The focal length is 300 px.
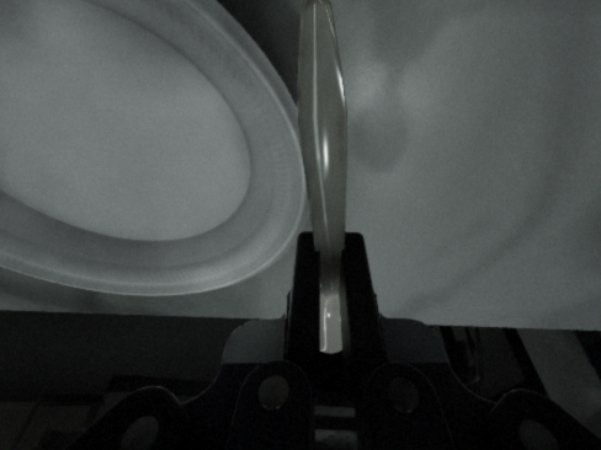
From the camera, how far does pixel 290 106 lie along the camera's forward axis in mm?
118

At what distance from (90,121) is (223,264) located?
0.375ft

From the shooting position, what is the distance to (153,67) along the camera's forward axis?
0.132 m

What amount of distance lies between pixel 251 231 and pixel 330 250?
12.2cm

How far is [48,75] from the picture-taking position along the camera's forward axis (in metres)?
0.138

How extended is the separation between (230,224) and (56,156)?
102mm

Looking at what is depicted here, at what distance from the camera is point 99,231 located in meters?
0.224

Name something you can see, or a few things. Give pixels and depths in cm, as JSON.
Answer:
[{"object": "white plastic spoon", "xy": [318, 108], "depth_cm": 5.3}]

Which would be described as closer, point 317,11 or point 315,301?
point 317,11

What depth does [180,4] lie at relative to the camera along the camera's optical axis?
0.092m

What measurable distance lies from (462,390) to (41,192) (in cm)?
23.9

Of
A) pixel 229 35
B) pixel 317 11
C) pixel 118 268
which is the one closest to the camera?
pixel 317 11

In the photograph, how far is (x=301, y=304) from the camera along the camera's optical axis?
0.068 meters

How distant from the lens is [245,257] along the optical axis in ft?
0.680

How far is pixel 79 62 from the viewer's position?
132 millimetres

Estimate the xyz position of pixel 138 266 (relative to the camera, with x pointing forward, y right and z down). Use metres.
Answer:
(0.231, -0.114, 0.026)

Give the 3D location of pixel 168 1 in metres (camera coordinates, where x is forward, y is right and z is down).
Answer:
(0.093, -0.043, -0.074)

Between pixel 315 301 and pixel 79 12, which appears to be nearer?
pixel 315 301
